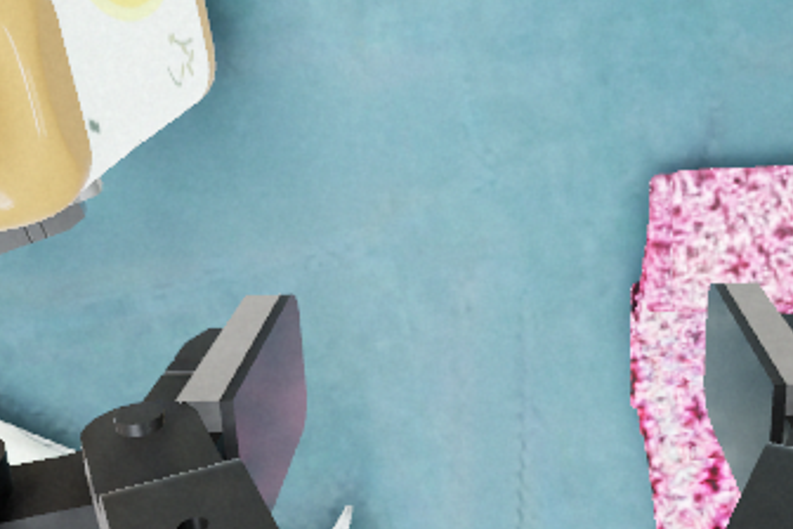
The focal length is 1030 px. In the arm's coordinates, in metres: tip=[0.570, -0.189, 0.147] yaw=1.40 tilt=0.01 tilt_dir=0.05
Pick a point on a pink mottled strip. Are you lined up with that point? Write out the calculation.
Pink mottled strip: pixel (662, 324)
Spot straight below the gripper: (499, 76)
Error right in the image ≈ 0.062 m
Error up in the image ≈ -0.101 m
Image right, in the arm's axes = (cos(yaw), sin(yaw)) = (cos(1.40), sin(1.40)) = (0.170, 0.985)
Image up, in the arm's axes = (-sin(yaw), cos(yaw)) = (-0.985, 0.170)
Move = error right × image right + error up × image up = 0.062 × (0.170, 0.985) + (-0.101) × (-0.985, 0.170) = (0.110, 0.044) m
Target = tip + move = (0.570, -0.189) + (0.110, 0.044) = (0.680, -0.145) m
Distance to move = √(0.110² + 0.044²) = 0.118 m
Lined up (within 0.02 m)? 0.118 ≥ 0.02, so no
